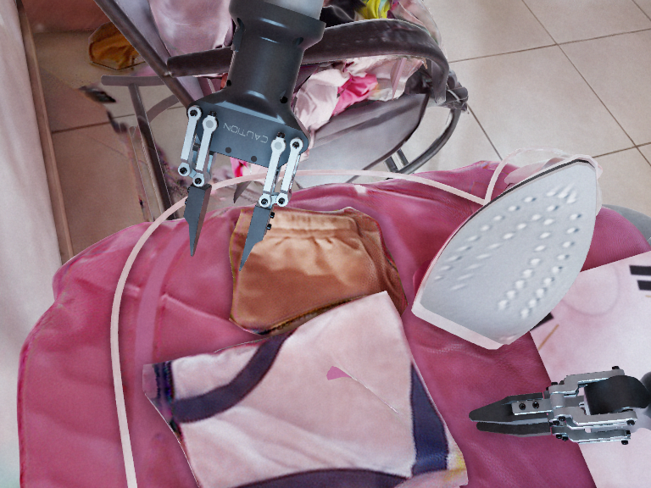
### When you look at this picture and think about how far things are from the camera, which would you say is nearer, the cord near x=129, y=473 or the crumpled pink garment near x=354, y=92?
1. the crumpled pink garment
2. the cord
2. the cord

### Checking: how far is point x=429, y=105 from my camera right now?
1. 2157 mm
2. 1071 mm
2. 1071 mm

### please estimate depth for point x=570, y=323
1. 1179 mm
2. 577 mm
2. 577 mm

